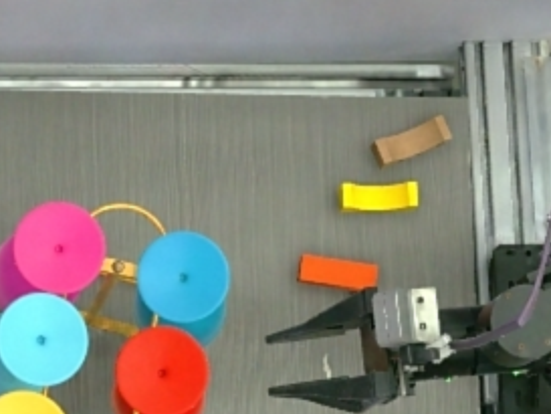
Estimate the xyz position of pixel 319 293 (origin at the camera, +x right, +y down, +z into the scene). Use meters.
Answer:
(0.044, 0.086, 2.016)

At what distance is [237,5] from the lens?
1.944 metres

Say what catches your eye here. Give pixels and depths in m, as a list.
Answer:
- orange red block (321,271): 2.007 m
- brown block (392,154): 2.040 m
- blue wine glass (39,340): 1.623 m
- red wine glass (168,376): 1.637 m

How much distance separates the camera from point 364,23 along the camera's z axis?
2023 millimetres

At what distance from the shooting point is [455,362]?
161.2 centimetres

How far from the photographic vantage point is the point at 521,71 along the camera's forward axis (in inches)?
82.73

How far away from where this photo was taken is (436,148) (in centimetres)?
206.8

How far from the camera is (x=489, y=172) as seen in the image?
2.079 m

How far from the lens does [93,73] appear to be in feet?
6.810

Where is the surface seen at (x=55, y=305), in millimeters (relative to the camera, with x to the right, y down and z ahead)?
(-177, 80, 1626)

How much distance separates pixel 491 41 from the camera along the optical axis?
210.3 centimetres
